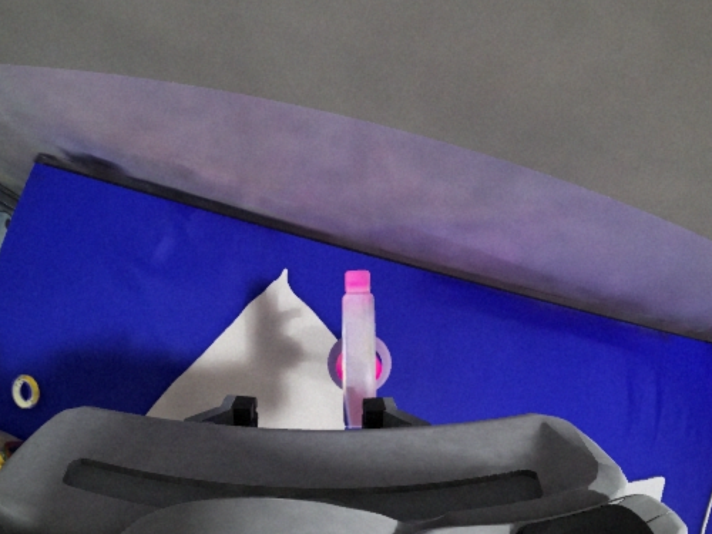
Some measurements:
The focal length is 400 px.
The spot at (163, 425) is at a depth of 12.9 cm.
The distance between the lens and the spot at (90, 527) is 7.0 cm.
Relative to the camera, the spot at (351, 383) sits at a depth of 22.3 cm.
